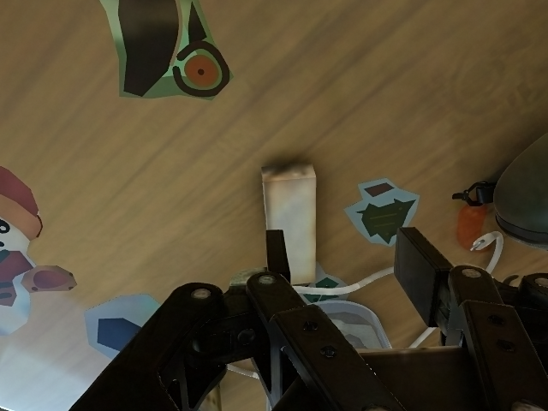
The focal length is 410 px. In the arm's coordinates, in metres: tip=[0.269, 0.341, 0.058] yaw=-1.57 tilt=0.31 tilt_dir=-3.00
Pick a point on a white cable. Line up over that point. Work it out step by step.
White cable: at (305, 290)
Going straight down, the gripper lands at: (314, 170)
Error right in the image ≈ -0.007 m
Error up in the image ≈ -0.052 m
Image right, in the arm's axes = (cos(yaw), sin(yaw)) = (cos(-1.57), sin(-1.57)) = (0.001, -1.000)
Image up, in the arm's axes = (-sin(yaw), cos(yaw)) = (1.000, 0.001)
Move = error right * image right + error up * image up = -0.007 * (0.001, -1.000) + (-0.052) * (1.000, 0.001) = (-0.052, 0.007) m
Goal = tip + move = (0.269, 0.341) + (-0.052, 0.007) = (0.217, 0.348) m
Distance to move = sqrt((-0.052)^2 + 0.007^2) = 0.052 m
Already lined up (within 0.02 m)? 0.052 >= 0.02, so no
